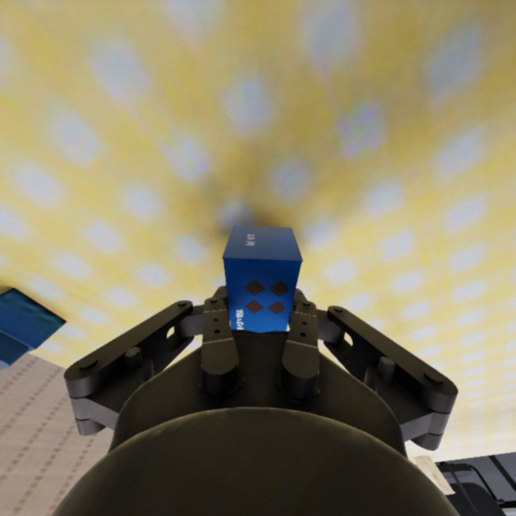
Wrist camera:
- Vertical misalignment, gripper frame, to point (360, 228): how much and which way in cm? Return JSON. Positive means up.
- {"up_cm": 5.6}
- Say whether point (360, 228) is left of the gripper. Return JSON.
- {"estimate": false}
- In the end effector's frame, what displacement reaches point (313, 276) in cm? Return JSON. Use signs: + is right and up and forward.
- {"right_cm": 5.9, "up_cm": 0.3, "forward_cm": 3.9}
